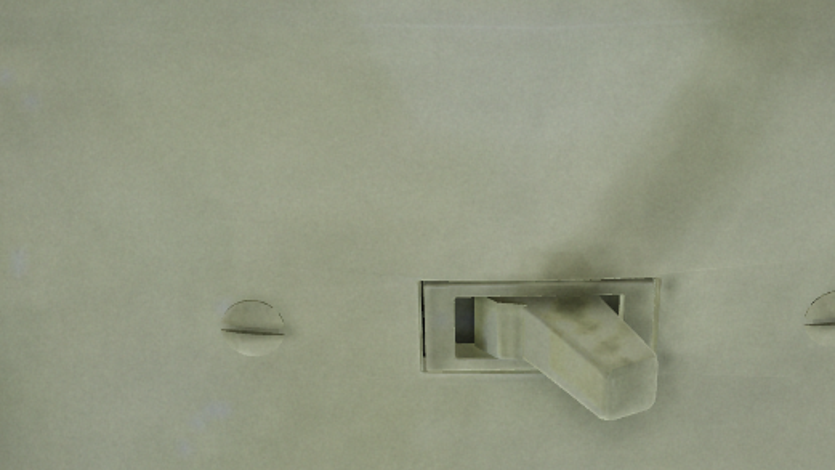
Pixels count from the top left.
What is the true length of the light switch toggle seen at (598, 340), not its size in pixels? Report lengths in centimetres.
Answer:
2 cm
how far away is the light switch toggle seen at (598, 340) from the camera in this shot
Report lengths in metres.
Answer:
0.12 m
